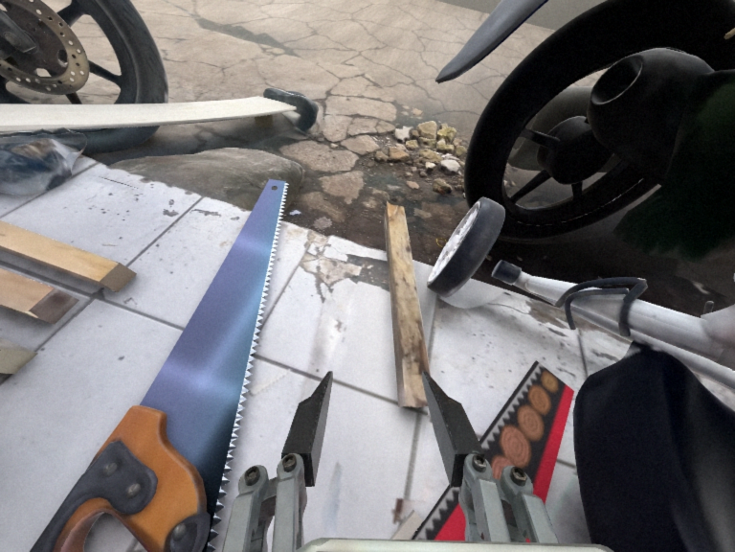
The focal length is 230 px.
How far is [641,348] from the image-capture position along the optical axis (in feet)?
0.517

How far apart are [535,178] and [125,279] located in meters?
0.749

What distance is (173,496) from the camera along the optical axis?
7.27 inches

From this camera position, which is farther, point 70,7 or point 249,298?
point 70,7

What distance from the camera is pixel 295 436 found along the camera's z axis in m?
0.105

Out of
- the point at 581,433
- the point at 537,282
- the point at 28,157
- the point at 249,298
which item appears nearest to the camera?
the point at 581,433

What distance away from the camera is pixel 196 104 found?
67.2cm

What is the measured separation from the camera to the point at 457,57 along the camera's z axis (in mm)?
375

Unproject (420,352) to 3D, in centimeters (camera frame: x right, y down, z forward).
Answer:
(5.8, 8.4, 25.7)

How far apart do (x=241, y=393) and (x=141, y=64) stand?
860mm

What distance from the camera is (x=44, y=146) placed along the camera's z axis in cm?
34.0

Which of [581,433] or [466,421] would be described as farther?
[581,433]

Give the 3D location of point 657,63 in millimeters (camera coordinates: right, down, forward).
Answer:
(324, -237, 262)

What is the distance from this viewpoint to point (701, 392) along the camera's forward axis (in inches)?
5.90

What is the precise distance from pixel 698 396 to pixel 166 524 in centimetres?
38.0

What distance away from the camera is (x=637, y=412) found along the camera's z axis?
0.506 feet

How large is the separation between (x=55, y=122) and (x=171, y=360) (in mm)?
536
